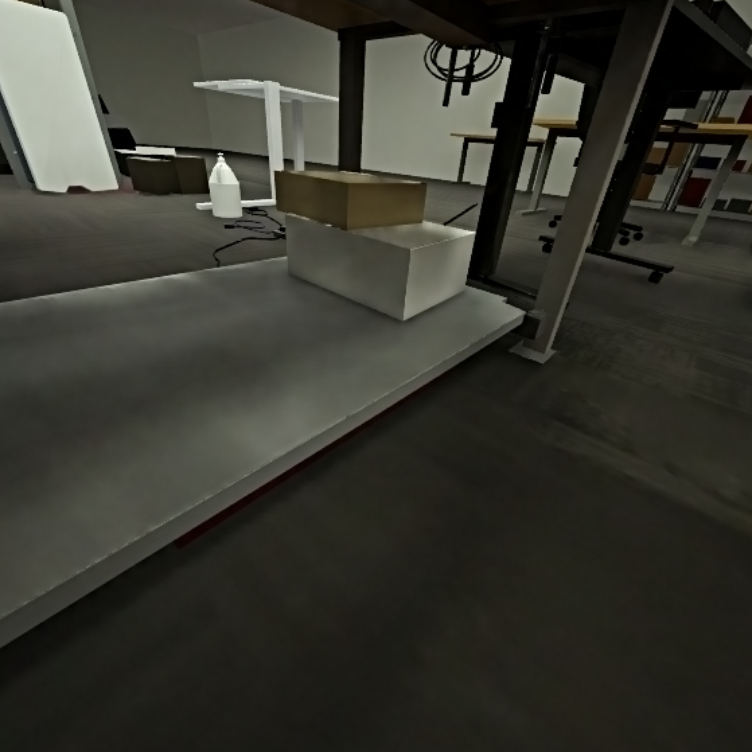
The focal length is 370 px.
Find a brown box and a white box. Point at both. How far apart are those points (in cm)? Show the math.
Brown box: at (308, 190), depth ≈ 83.3 cm
White box: at (429, 273), depth ≈ 77.1 cm
Gap in the image plane ≈ 33.8 cm
Depth gap = 83.3 − 77.1 = 6.2 cm
Distance = √(gap in the image plane² + depth gap²) = √(33.8² + 6.2²) = 34.4 cm
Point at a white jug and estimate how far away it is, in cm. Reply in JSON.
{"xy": [222, 201], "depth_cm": 214.4}
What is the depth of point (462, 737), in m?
0.31
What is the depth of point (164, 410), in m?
0.46
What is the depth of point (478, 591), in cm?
42.2
